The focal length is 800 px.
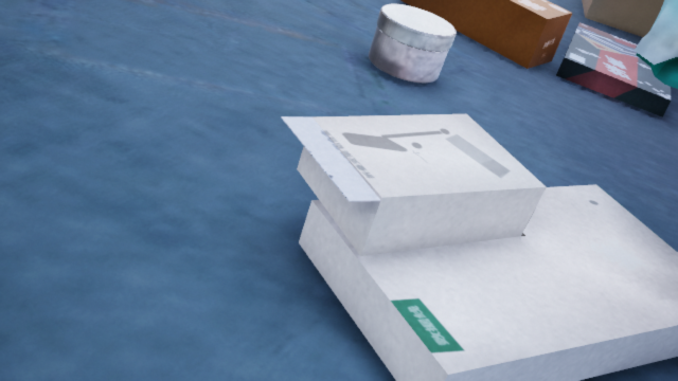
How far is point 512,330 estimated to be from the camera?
1.035 feet

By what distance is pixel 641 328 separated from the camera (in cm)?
34.3

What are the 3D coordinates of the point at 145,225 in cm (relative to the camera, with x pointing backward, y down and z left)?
(-35.0, 1.6, 8.5)

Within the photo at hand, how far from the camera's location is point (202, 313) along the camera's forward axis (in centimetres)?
31.2

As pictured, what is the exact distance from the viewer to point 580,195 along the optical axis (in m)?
0.441

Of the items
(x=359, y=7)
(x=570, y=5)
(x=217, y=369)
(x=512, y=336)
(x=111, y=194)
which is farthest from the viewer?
(x=570, y=5)

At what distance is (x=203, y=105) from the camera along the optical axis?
46.2 centimetres

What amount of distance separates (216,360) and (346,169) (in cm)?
9.3

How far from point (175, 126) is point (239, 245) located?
10.5cm

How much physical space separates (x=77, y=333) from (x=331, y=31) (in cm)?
39.9

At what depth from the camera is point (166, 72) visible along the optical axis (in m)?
0.484

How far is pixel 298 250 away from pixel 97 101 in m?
0.149

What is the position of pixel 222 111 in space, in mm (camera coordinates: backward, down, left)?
(-462, -46, 67)

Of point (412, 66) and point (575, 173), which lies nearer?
point (575, 173)

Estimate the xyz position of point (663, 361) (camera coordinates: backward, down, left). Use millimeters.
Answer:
(-373, 80, -152)

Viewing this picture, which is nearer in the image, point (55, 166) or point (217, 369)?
point (217, 369)

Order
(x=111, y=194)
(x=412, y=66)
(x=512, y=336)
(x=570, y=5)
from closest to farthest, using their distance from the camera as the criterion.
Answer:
(x=512, y=336)
(x=111, y=194)
(x=412, y=66)
(x=570, y=5)

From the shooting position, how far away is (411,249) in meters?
0.344

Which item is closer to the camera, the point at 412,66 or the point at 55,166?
the point at 55,166

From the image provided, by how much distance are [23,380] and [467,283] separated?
17.5 centimetres

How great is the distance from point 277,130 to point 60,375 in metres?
0.224

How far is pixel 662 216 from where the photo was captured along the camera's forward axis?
0.511 meters

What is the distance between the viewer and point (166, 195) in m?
0.374
